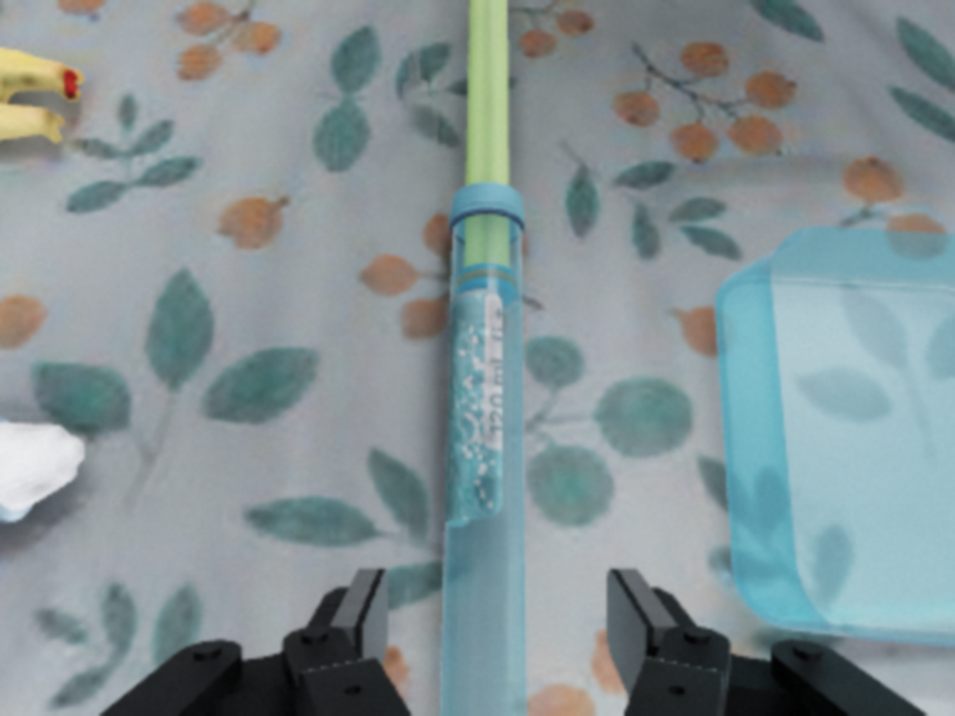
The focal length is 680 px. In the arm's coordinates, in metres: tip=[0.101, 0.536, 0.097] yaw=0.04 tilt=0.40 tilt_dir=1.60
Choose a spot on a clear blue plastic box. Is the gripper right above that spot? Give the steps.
Clear blue plastic box: at (943, 399)
Going straight down, the gripper lands at: (492, 609)
Offset right in the image ≈ 0.175 m
Offset up in the image ≈ 0.075 m
Image right, in the arm's axes = (cos(yaw), sin(yaw)) = (cos(0.04), sin(0.04)) = (0.999, 0.040)
Image up, in the arm's axes = (-sin(yaw), cos(yaw)) = (-0.040, 0.999)
Move = offset right × image right + offset up × image up = 0.175 × (0.999, 0.040) + 0.075 × (-0.040, 0.999) = (0.172, 0.082) m
Goal = tip + move = (0.101, 0.536) + (0.172, 0.082) = (0.273, 0.618) m
Length of the move = √(0.172² + 0.082²) = 0.191 m
Lined up (within 0.02 m)? 0.191 ≥ 0.02, so no
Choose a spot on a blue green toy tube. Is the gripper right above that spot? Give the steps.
Blue green toy tube: at (496, 421)
Going straight down, the gripper lands at: (492, 609)
Offset right in the image ≈ 0.002 m
Offset up in the image ≈ 0.059 m
Image right, in the arm's axes = (cos(yaw), sin(yaw)) = (cos(0.04), sin(0.04)) = (0.999, 0.040)
Image up, in the arm's axes = (-sin(yaw), cos(yaw)) = (-0.040, 0.999)
Move = offset right × image right + offset up × image up = 0.002 × (0.999, 0.040) + 0.059 × (-0.040, 0.999) = (0.000, 0.059) m
Goal = tip + move = (0.101, 0.536) + (0.000, 0.059) = (0.101, 0.595) m
Length of the move = √(0.000² + 0.059²) = 0.059 m
Lined up (within 0.02 m)? 0.059 ≥ 0.02, so no
